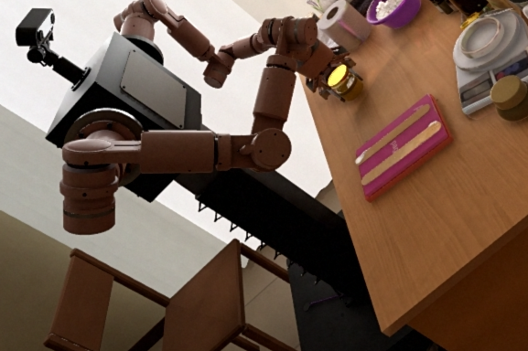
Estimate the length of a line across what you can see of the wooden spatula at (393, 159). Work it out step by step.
Physical size ≈ 20.3 cm
Edge pixels: (362, 184), (440, 122)
Size in the image = √((440 − 362)² + (184 − 122)²) = 100 px
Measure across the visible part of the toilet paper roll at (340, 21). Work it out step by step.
Physical size ≈ 14.6 cm
Edge pixels: (326, 9), (363, 41)
Size in the image = √((363 − 326)² + (41 − 9)²) = 49 px
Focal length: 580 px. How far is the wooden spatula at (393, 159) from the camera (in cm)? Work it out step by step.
Distance from the camera = focal length × physical size ÷ size in the image = 580 × 20.3 ÷ 100 = 117.7 cm
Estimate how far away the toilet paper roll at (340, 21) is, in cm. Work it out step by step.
Distance from the camera = focal length × physical size ÷ size in the image = 580 × 14.6 ÷ 49 = 172.8 cm
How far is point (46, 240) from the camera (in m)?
2.670
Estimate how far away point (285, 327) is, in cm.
233.5
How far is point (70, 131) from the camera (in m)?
1.155
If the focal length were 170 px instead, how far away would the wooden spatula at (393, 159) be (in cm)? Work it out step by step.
Distance from the camera = focal length × physical size ÷ size in the image = 170 × 20.3 ÷ 100 = 34.5 cm
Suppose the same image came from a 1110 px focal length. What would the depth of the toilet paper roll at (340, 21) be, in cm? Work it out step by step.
Distance from the camera = focal length × physical size ÷ size in the image = 1110 × 14.6 ÷ 49 = 330.7 cm
